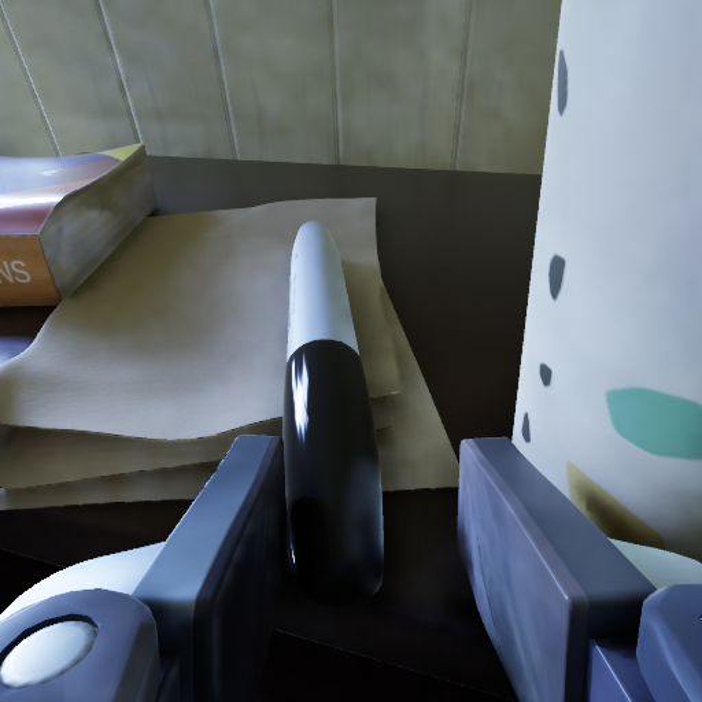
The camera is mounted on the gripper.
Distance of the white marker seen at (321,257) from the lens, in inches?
5.4 in
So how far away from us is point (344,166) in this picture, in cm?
29.4 cm
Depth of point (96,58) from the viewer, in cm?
32.4 cm
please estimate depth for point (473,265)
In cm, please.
17.5 cm
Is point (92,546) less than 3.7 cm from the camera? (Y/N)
N
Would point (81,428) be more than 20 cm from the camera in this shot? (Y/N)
N
